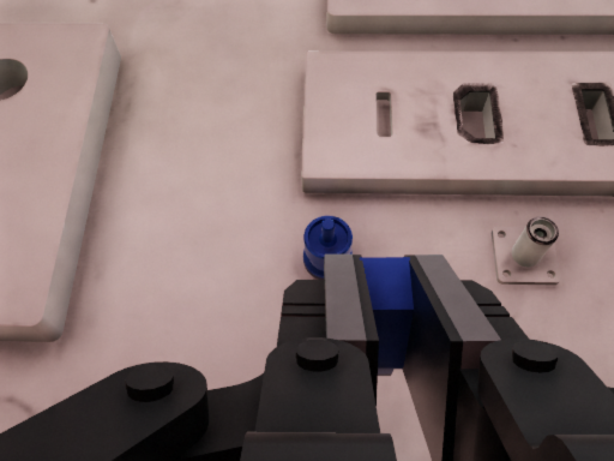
**What distance is the spot at x=266, y=113 from the camera at?
(a) 204 mm (b) 430 mm**
(a)

**At what distance from the camera does the spot at x=107, y=389 appear?
(a) 66 mm (b) 34 mm (c) 18 mm (d) 9 mm**
(a)

**The spot at x=546, y=31 vs the spot at x=414, y=189: is the first one nearer the camera?
(a) No (b) Yes**
(a)

**What's the distance to the spot at x=244, y=226 from the camera position?
(a) 108 mm (b) 318 mm (c) 185 mm**
(c)

